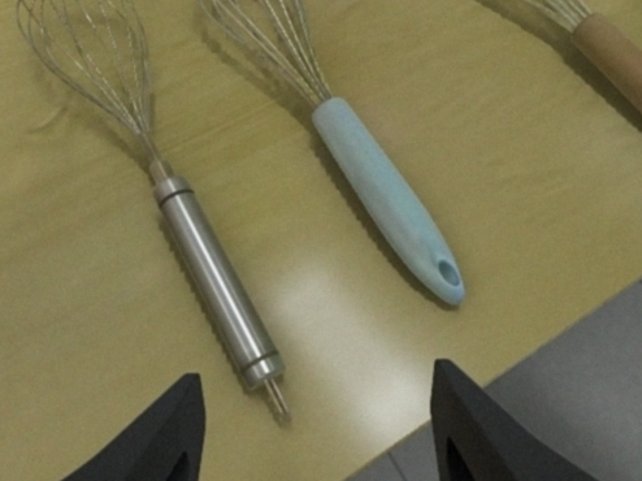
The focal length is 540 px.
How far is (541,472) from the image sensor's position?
6.9 cm

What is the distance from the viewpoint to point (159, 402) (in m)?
0.098

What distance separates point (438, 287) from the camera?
260 millimetres

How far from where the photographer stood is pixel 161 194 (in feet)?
0.877

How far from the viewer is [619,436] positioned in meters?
0.941

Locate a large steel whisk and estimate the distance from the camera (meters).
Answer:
(196,237), 0.258 meters

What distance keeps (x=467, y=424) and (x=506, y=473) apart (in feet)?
0.052

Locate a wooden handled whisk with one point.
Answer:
(590, 33)

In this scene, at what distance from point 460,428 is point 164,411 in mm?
50

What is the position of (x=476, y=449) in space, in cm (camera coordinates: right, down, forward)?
(2.4, 3.1, 8.3)

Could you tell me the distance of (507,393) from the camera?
97.5 centimetres

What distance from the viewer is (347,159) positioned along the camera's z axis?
28.0cm

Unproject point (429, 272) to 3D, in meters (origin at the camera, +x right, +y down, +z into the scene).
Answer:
(0.052, 0.015, 0.260)

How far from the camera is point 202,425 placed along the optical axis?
11.5 centimetres

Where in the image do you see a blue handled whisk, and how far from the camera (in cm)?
(334, 128), 28.5 cm
